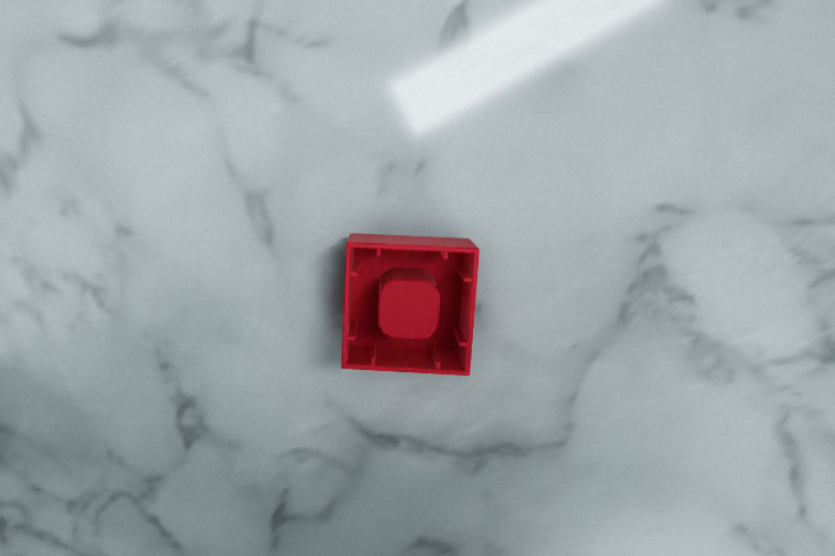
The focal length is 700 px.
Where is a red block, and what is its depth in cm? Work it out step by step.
Position in the image: (432, 321)
Edge pixels: (405, 372), (413, 236)
Size in the image = √((413 - 405)² + (372 - 236)²) = 136 px
Physical size ≈ 3.4 cm
Distance = focal length × physical size / size in the image = 700 × 3.4 / 136 = 17.5 cm
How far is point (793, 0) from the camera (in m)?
0.172
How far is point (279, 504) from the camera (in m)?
0.206
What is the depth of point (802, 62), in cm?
17.4
